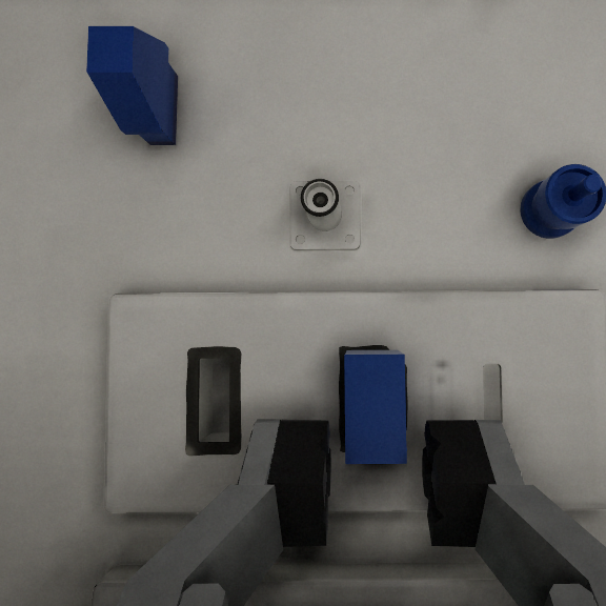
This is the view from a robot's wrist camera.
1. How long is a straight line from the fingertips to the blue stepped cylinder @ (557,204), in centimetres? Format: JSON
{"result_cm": 6.5}
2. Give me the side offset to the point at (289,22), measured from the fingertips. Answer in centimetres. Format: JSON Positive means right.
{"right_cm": -2.2}
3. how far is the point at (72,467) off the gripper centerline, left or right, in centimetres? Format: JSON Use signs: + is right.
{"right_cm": -7.5}
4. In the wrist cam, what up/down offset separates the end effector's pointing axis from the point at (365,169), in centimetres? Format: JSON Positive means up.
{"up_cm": 4.4}
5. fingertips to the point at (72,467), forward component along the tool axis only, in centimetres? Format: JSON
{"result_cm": 0.8}
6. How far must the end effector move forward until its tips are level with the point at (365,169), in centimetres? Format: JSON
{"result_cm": 4.9}
